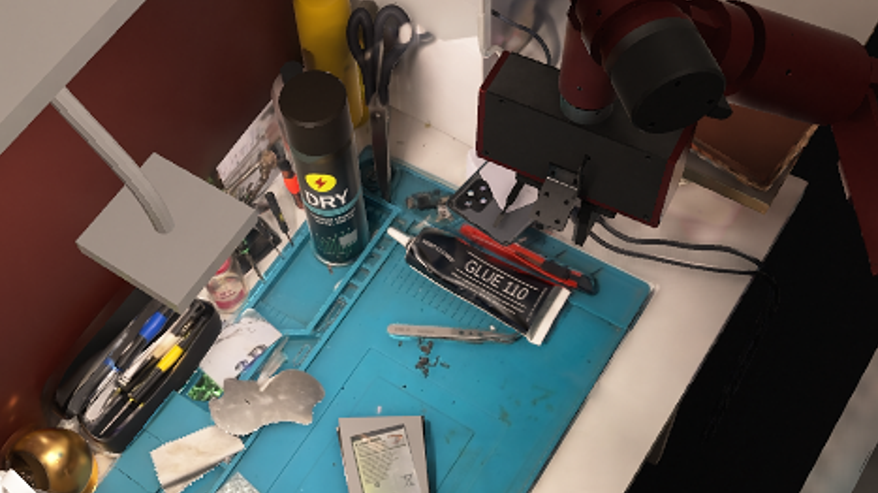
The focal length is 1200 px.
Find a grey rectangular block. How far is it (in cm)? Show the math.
Pixel: (367, 445)
Edge pixels: (346, 471), (426, 463)
Apparent size = √((426 − 346)² + (471 − 463)²) = 80 px
True size ≈ 6.6 cm
Distance from the camera = focal length × true size ÷ apparent size = 1200 × 6.6 ÷ 80 = 99.0 cm
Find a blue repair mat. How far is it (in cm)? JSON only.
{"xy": [470, 477], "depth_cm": 98.8}
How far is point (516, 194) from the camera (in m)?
1.058
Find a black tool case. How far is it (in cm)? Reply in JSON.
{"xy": [93, 367], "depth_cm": 105.4}
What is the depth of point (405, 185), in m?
1.143
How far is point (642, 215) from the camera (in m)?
0.888
